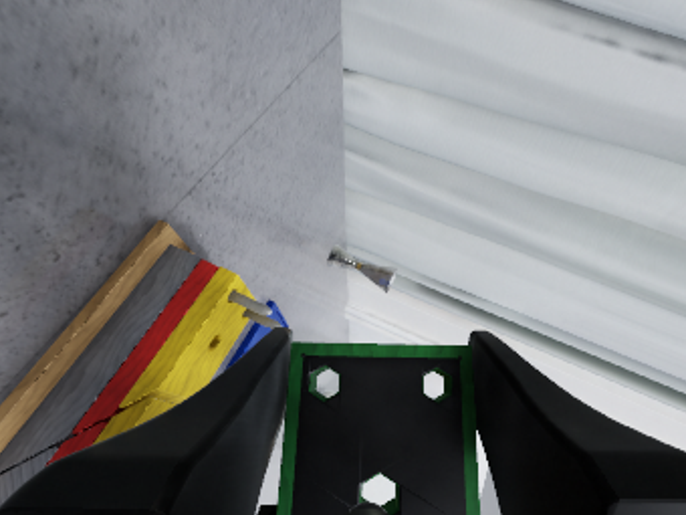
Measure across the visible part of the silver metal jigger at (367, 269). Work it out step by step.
Actual span ≈ 11.9 cm
Endpoints: (329, 252), (393, 281)
Apparent span = √((393 - 329)² + (281 - 252)²) = 70 px
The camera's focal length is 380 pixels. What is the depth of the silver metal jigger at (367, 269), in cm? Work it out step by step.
Depth = focal length × actual span / apparent span = 380 × 11.9 / 70 = 64.6 cm
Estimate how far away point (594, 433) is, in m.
0.07
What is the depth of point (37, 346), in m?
0.20
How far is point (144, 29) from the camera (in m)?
0.19
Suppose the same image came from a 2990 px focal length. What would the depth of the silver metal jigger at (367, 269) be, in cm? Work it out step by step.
Depth = focal length × actual span / apparent span = 2990 × 11.9 / 70 = 508.3 cm
